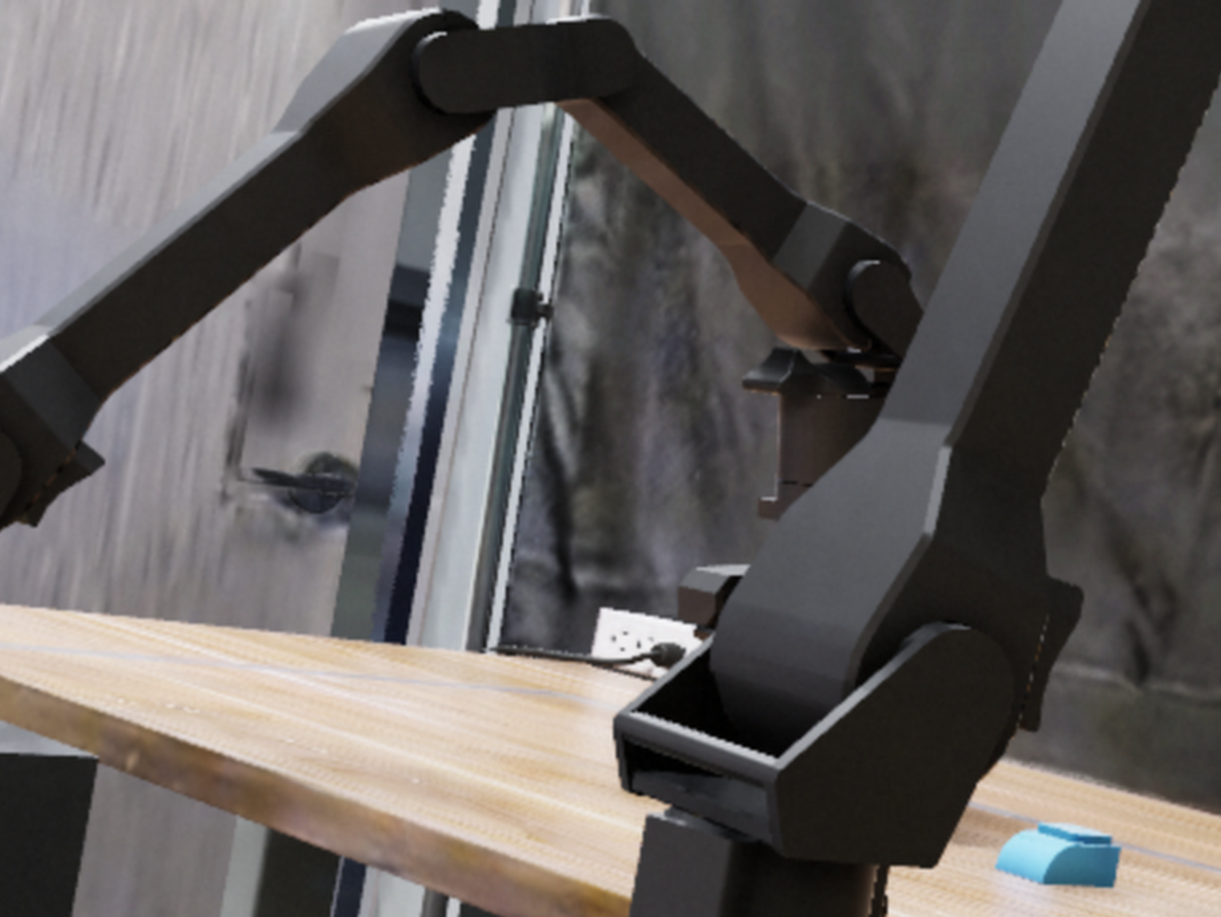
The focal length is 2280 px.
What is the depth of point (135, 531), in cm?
286.7
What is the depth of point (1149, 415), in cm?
159.0
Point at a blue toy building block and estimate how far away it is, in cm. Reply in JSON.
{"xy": [1071, 861], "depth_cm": 103.7}
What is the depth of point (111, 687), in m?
1.138
